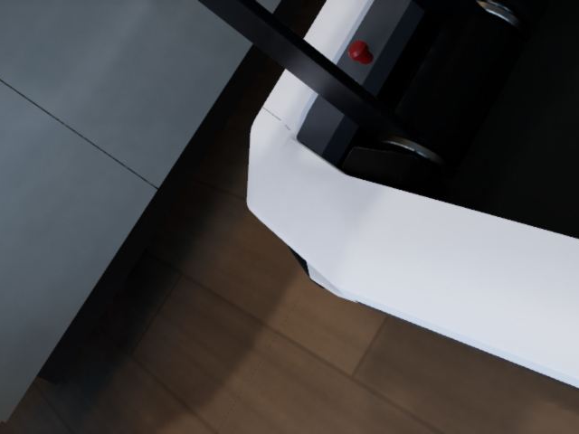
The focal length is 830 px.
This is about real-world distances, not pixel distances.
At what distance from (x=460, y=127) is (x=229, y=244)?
60.0 cm

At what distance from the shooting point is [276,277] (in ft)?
4.09

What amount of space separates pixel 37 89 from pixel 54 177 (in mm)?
129

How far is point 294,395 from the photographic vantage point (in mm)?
1089

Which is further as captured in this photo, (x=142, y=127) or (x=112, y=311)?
(x=112, y=311)

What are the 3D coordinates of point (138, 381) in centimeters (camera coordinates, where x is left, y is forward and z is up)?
(24.7, 135.3, -26.9)

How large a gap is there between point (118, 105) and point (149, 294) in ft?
1.29

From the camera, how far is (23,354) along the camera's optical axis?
122.4cm

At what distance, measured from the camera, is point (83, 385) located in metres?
1.46

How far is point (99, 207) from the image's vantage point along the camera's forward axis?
4.062ft

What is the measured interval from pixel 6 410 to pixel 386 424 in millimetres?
599

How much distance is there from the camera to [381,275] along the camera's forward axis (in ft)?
2.36

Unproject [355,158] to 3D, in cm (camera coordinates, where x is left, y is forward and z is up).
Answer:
(-7.1, 89.7, 6.3)

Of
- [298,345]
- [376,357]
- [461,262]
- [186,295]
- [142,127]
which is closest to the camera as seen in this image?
[461,262]

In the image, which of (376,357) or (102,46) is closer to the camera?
(376,357)

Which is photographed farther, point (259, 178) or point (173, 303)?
point (173, 303)

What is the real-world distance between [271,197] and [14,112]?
45.2 cm

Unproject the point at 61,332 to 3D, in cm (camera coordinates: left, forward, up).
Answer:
(34.5, 124.8, -17.4)

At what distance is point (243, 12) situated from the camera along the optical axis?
788mm

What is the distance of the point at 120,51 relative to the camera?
1.21 metres

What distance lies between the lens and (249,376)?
117.1 cm

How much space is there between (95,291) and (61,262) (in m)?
0.32

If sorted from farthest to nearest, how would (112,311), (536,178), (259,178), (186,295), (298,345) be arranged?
(112,311)
(186,295)
(298,345)
(259,178)
(536,178)
